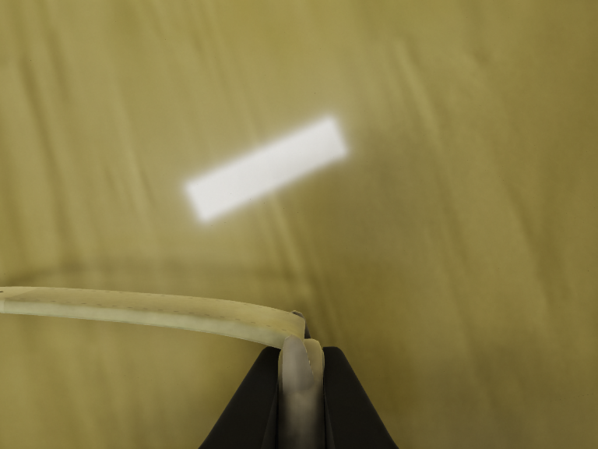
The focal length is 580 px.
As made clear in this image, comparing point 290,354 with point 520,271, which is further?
point 520,271

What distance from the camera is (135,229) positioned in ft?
0.491

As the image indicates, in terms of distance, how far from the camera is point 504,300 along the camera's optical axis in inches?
5.88

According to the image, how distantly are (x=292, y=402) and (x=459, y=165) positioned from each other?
8.3cm

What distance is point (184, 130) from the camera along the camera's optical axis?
0.147 metres

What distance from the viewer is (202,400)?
0.502 ft

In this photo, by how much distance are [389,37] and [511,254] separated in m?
0.063

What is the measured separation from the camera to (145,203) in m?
0.149

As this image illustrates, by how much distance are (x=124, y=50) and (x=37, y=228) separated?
5.0 cm

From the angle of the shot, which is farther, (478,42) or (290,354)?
(478,42)

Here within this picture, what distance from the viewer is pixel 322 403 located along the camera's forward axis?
89 mm

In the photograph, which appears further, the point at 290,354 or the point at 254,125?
the point at 254,125

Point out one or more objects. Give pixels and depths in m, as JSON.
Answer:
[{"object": "beige watch", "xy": [294, 380], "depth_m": 0.090}]

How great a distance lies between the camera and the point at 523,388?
0.496 ft

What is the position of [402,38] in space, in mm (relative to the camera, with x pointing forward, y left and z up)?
(145, -26, 46)

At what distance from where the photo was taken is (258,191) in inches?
5.84

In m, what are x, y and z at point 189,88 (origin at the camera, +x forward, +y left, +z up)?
(0.147, 0.027, 0.034)

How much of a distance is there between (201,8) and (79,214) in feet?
0.198
